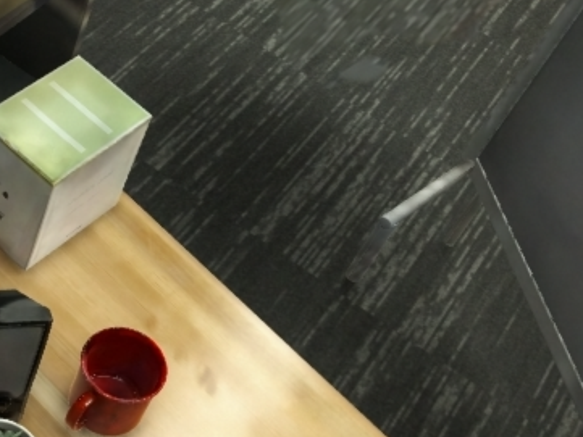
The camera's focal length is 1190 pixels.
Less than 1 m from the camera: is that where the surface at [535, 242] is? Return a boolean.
false
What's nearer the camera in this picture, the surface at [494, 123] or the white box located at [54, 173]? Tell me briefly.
The closer one is the white box located at [54, 173].
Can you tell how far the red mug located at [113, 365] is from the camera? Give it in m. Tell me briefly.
Maybe 1.24 m.
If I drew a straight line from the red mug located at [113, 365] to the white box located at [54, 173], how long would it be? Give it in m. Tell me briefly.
About 0.21 m apart.
